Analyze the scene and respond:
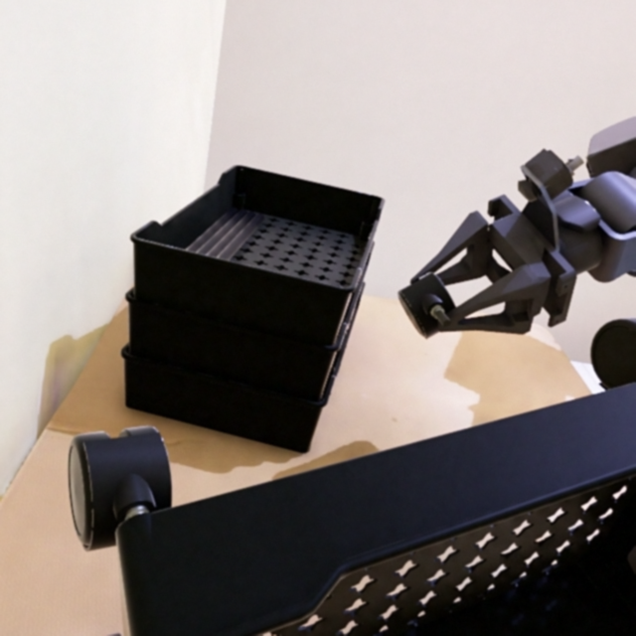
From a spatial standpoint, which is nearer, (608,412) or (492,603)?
(608,412)

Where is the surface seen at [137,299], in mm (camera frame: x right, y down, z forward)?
(-155, -16, 594)

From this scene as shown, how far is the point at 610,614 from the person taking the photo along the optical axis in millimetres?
446

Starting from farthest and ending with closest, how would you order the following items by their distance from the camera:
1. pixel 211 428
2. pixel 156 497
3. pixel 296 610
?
pixel 211 428 → pixel 156 497 → pixel 296 610

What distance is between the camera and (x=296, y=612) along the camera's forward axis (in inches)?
8.71

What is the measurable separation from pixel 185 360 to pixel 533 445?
378mm

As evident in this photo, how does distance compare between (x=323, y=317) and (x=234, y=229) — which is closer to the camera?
(x=323, y=317)

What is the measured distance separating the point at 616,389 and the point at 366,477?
147mm

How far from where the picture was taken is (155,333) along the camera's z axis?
606 mm

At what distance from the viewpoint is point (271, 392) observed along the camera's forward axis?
1.988 ft

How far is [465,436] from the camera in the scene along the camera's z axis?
0.992ft

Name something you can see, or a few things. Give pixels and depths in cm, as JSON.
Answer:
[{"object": "black caster wheel", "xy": [417, 296], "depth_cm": 53.6}, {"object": "crate", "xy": [270, 366], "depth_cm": 59.9}]

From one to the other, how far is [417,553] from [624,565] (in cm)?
18.2

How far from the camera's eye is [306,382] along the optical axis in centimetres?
60.0

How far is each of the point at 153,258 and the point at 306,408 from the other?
18.3cm

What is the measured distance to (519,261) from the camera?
21.05 inches

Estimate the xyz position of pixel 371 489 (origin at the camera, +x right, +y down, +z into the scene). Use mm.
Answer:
(21, 67, 271)

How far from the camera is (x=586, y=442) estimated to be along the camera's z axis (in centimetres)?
30.6
